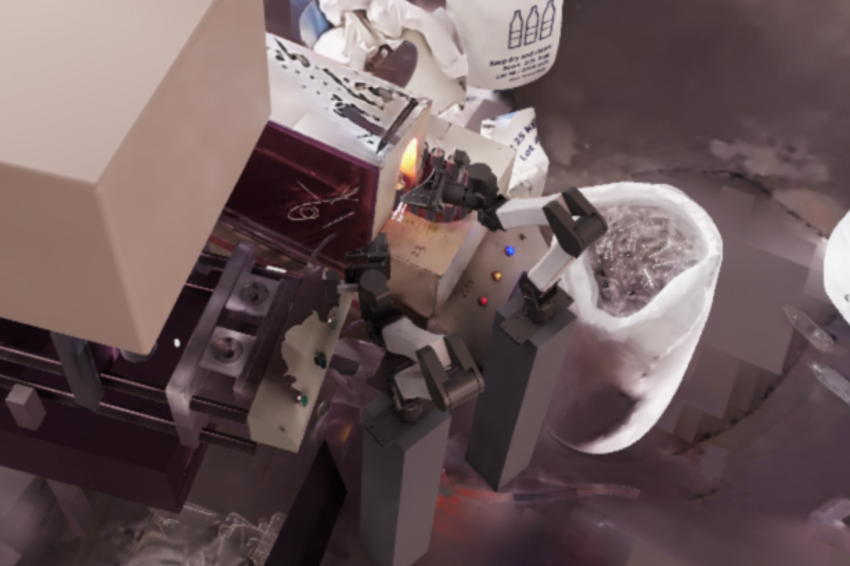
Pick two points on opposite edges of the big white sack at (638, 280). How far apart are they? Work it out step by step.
Real size ~ 84.2 cm
Edge pixels: (602, 453), (658, 184)
Apparent size = sqrt((658 - 602)**2 + (453 - 184)**2) = 275 px
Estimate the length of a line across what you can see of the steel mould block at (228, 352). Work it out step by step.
Real size ~ 9.6 cm
Edge pixels: (207, 343), (246, 359)
Apparent size = sqrt((246 - 207)**2 + (359 - 343)**2) = 42 px
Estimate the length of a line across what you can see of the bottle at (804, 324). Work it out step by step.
Real size ~ 19.8 cm
Edge pixels: (784, 305), (829, 347)
Apparent size = sqrt((829 - 784)**2 + (347 - 305)**2) = 62 px
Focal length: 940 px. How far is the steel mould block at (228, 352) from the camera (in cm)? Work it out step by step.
Depth = focal length * real size / apparent size = 940 * 9.6 / 42 = 214.9 cm
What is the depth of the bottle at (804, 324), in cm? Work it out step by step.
Depth = focal length * real size / apparent size = 940 * 19.8 / 62 = 300.2 cm
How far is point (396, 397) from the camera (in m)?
2.015
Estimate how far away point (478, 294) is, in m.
2.679
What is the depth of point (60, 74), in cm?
148.8
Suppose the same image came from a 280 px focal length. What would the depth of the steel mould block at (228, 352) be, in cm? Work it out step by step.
Depth = focal length * real size / apparent size = 280 * 9.6 / 42 = 64.0 cm
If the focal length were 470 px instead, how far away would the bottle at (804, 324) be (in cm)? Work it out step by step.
Depth = focal length * real size / apparent size = 470 * 19.8 / 62 = 150.1 cm
